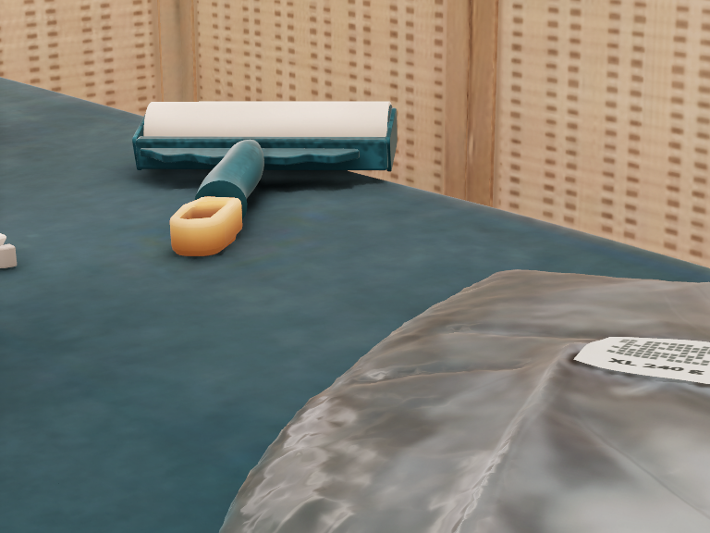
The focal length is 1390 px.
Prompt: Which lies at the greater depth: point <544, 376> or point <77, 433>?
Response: point <77, 433>

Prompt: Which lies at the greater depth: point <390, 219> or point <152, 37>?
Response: point <152, 37>

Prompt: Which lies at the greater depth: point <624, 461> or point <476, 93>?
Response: point <476, 93>

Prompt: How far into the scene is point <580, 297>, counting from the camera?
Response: 20.6 inches

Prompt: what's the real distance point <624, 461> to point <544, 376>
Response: 2.1 inches

